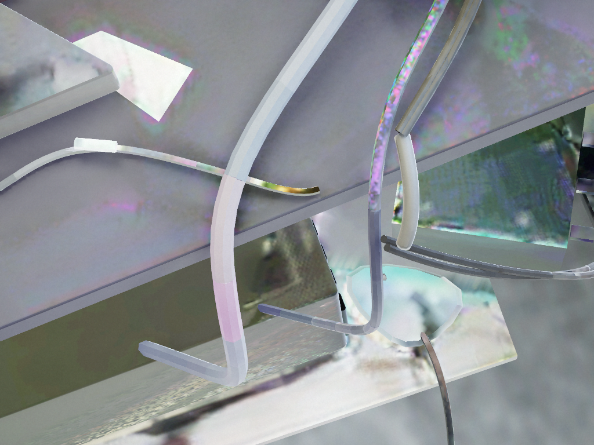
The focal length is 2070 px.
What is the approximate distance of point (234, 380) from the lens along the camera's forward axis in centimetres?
116.8

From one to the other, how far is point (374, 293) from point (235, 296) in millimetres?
88

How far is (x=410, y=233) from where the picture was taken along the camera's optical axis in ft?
3.332

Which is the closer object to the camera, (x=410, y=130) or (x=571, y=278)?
(x=410, y=130)

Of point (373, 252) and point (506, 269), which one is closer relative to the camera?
point (373, 252)

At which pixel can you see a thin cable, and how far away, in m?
(373, 243), 1.034 m

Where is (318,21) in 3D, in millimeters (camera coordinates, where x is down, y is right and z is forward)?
(-98, 11, 1011)

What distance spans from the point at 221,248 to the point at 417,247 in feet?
0.347

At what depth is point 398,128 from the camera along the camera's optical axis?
39.88 inches

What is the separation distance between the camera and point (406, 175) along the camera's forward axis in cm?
101.0

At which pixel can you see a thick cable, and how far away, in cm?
[284, 81], 100.8 cm

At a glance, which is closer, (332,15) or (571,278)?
(332,15)

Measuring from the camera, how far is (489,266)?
1098 millimetres

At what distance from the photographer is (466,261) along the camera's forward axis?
108.2 centimetres

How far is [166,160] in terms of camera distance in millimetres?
1027

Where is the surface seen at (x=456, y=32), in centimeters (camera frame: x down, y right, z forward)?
(-9.3, 7.8, 101.0)

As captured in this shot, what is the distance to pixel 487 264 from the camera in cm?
109.7

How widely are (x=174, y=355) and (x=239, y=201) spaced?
0.388 m

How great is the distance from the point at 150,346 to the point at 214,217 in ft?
1.383
